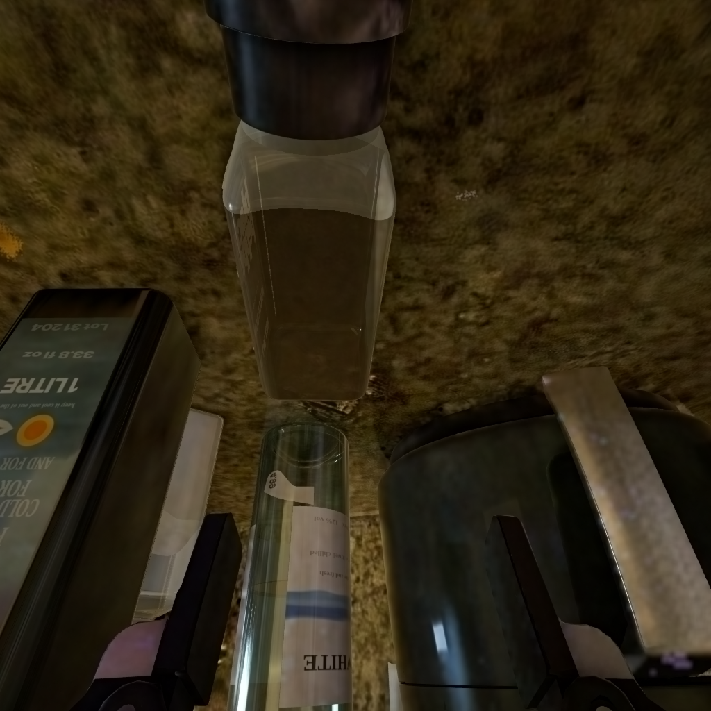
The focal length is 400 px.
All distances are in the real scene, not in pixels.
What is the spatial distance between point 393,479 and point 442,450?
0.05m

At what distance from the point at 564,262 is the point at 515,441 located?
0.391 ft

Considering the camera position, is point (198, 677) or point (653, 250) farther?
point (653, 250)

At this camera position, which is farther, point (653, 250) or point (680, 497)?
point (680, 497)

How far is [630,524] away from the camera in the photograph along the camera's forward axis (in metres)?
0.17

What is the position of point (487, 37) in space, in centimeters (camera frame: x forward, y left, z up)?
(13.3, -4.4, 10.6)

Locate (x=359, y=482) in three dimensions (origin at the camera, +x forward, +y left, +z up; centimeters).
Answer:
(43.8, -0.4, -14.0)

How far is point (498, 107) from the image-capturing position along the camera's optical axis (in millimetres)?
149

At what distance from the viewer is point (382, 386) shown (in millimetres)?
292

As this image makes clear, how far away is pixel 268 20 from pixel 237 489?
0.43 m

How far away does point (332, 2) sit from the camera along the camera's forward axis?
84mm

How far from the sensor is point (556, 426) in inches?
10.36

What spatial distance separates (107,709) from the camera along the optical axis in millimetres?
73

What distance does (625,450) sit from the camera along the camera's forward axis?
0.19 m

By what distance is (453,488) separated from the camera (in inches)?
10.36

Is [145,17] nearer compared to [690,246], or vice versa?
[145,17]

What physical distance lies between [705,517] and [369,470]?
26.4cm

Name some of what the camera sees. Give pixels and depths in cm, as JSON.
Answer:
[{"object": "clear glass bottle", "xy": [284, 565], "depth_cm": 25.9}, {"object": "spice shaker", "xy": [337, 264], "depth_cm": 13.6}]
